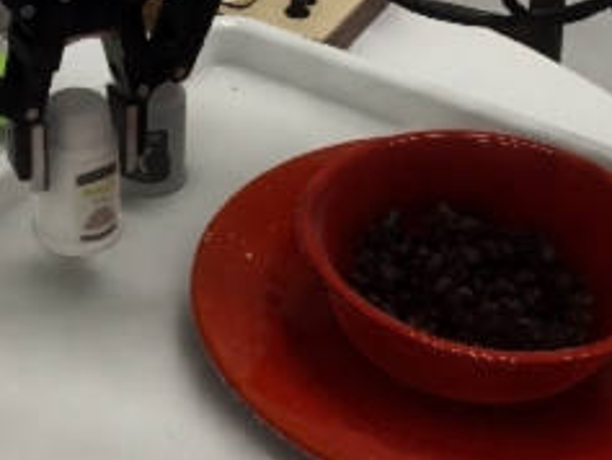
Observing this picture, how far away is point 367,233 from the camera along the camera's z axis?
2.014ft

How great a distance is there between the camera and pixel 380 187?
0.636 meters

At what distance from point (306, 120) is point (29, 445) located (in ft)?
0.954

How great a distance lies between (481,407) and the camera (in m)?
0.575

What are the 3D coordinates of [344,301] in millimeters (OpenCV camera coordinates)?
(15, 29, 538)

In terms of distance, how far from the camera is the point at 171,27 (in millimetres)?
576

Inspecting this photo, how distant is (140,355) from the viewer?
22.92 inches

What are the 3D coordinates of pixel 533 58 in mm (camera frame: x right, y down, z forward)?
(137, -106, 837)

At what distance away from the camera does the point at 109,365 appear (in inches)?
22.62

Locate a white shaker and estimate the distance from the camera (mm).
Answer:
[71,197], 571 mm

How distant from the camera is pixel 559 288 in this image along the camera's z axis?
0.624 m

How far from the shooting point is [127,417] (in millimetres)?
551

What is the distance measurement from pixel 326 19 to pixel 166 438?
34.0cm
